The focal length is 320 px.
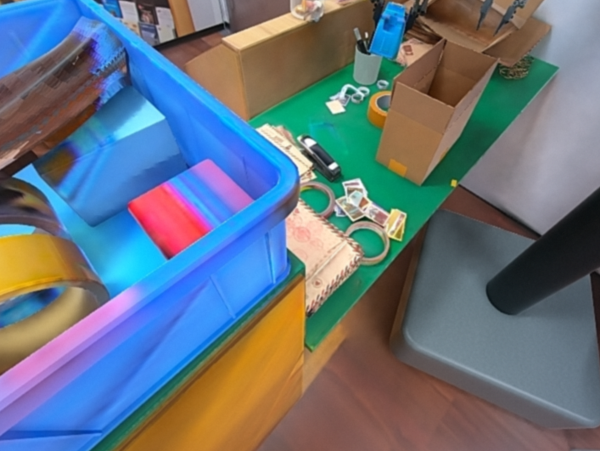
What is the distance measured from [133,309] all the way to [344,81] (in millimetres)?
914

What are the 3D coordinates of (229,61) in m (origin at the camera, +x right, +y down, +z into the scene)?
(-0.161, -0.388, 0.716)

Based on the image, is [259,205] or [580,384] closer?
[259,205]

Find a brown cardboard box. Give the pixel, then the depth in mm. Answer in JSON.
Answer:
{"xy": [430, 99], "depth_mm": 525}

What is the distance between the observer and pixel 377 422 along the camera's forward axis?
1099mm

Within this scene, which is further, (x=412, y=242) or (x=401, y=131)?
(x=412, y=242)

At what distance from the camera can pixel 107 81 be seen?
259mm

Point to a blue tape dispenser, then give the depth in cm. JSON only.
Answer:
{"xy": [385, 32], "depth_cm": 50.7}

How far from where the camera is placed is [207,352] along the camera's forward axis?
25.5 centimetres

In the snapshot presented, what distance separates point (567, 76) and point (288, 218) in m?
1.170

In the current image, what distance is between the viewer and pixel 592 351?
0.944 metres

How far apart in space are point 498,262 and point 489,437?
56.5 centimetres

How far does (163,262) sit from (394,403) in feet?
3.612

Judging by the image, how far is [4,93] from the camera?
0.248m

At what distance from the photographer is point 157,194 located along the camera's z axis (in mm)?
211

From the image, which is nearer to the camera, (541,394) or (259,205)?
(259,205)

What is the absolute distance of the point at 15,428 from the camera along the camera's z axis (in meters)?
0.159

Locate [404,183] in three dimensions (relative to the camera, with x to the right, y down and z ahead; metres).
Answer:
(0.241, -0.099, 0.693)

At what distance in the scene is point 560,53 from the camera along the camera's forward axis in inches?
37.14

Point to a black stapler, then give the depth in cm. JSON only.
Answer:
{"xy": [306, 143], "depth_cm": 69.1}
